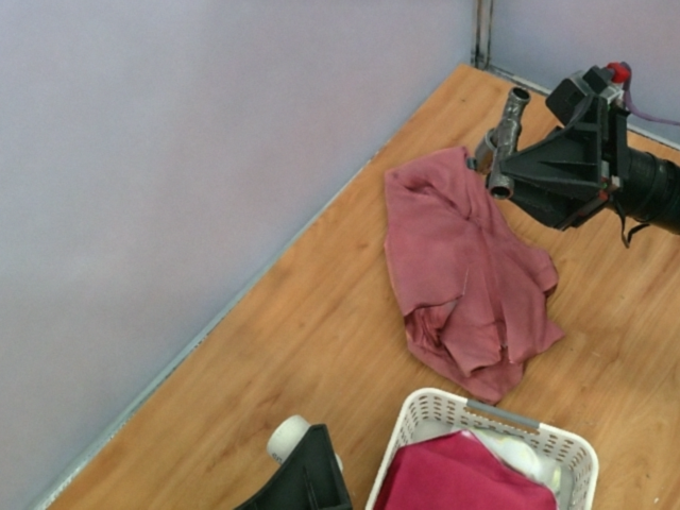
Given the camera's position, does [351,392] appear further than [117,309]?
Yes

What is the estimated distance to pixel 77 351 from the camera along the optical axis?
75.0 centimetres

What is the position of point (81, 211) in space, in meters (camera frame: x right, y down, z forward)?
(-0.262, -0.044, 0.653)

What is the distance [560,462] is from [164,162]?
564mm

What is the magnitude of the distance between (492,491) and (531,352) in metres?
0.204

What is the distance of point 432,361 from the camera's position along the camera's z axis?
2.682 feet

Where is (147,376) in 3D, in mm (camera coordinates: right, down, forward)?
(-265, 167, 883)

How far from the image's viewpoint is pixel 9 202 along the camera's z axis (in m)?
0.584

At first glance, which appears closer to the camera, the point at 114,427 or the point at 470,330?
the point at 470,330

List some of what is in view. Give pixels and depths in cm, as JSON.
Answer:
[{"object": "white plastic basket", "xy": [570, 483], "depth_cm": 72.6}, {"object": "dark grey water faucet", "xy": [517, 99], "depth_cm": 54.6}, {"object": "dusty red cloth", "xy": [453, 247], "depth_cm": 88.0}]

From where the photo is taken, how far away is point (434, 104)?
3.519ft

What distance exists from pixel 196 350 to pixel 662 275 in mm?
638

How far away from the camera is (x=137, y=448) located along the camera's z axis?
0.825m

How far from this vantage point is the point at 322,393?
32.63 inches

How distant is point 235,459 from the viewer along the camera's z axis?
79.9cm

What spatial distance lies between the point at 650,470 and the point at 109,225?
0.661m

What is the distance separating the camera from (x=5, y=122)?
544mm
